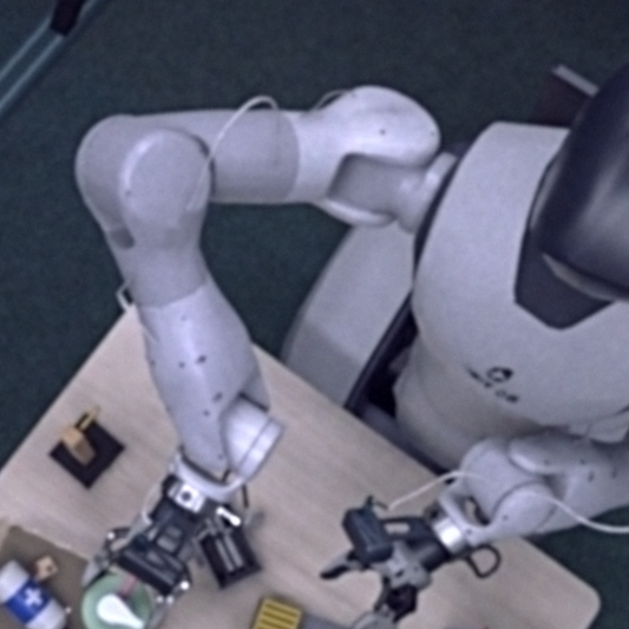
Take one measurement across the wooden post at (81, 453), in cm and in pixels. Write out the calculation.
Real size ≈ 7.9 cm
Opposite edges: (66, 470), (104, 428)
Apparent size = sqrt((104 - 66)^2 + (470 - 428)^2) = 57 px
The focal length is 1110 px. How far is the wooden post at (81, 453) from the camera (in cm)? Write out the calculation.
Depth = focal length * real size / apparent size = 1110 * 7.9 / 57 = 153.8 cm
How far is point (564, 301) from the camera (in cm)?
109.3
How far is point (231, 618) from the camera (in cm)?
154.8
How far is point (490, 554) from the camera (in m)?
1.59
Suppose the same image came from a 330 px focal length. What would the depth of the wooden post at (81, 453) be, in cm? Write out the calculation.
Depth = focal length * real size / apparent size = 330 * 7.9 / 57 = 45.7 cm
